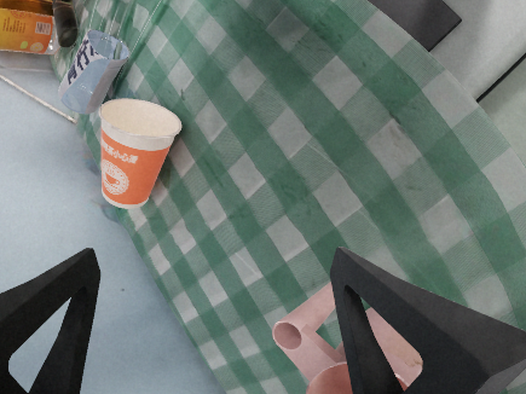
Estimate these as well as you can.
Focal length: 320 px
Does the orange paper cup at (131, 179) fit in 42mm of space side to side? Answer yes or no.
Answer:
No
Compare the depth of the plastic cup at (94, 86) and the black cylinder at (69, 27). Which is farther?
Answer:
The black cylinder
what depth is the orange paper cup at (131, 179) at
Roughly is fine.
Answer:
34cm
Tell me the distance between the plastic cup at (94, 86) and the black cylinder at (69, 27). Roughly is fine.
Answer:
20cm
